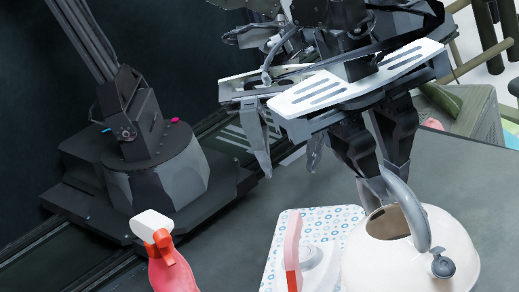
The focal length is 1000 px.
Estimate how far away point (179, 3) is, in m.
1.492
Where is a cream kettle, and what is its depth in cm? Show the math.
Location: (403, 286)
Edges: (346, 239), (480, 265)
Span in the image = sqrt((480 - 346)**2 + (265 - 239)**2) = 136 px
True span ~ 11.9 cm
Distance = focal length * true span / span in the image = 1000 * 11.9 / 136 = 87.5 cm
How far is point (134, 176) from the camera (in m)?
1.260
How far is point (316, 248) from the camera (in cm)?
110.4
